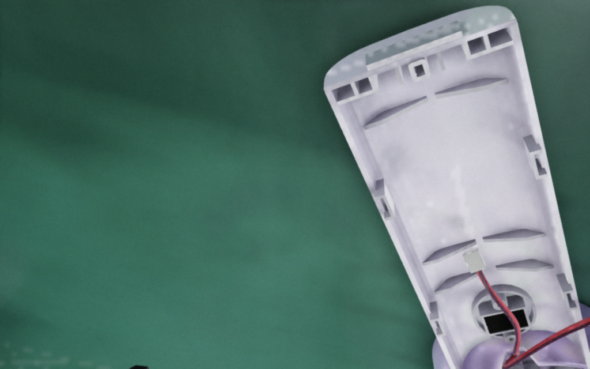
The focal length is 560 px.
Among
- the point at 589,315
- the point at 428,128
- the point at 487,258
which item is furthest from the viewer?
the point at 589,315

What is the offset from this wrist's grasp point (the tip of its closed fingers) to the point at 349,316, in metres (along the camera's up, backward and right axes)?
(-0.007, -0.100, 0.019)

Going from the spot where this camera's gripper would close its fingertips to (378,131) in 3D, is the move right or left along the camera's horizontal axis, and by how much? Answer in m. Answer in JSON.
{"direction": "right", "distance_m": 0.019}

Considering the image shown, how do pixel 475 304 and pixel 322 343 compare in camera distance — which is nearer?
pixel 475 304

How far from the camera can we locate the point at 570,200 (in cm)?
16.8

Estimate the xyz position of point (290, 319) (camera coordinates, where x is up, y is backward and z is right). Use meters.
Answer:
(-0.052, -0.212, -0.002)

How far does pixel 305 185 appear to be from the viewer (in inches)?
6.82

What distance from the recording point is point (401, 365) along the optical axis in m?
0.22

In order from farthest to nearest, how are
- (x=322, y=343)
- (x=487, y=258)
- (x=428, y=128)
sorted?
1. (x=322, y=343)
2. (x=487, y=258)
3. (x=428, y=128)

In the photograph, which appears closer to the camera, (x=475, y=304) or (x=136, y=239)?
(x=475, y=304)

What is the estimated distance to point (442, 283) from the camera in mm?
168

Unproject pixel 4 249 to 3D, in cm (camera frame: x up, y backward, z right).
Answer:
(-2.4, -20.2, -10.6)

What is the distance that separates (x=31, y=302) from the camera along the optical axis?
0.22 metres

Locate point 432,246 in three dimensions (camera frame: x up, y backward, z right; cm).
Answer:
(-1.8, -16.1, 4.0)

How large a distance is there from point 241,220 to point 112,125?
5.1 cm

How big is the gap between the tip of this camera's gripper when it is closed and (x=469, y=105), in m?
0.08

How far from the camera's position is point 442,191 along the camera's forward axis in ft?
0.49

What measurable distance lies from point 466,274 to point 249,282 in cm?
7.7

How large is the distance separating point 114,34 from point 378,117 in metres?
0.07

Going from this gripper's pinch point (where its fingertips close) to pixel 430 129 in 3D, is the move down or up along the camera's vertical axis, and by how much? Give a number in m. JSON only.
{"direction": "up", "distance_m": 0.056}

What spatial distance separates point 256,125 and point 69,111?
0.06 metres

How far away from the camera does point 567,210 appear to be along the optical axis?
17.1 centimetres

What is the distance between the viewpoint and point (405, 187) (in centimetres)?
14.8

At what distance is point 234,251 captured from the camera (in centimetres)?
19.3

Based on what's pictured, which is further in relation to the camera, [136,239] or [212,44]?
[136,239]

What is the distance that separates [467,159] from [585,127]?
3.8 cm

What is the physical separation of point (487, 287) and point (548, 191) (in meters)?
0.03
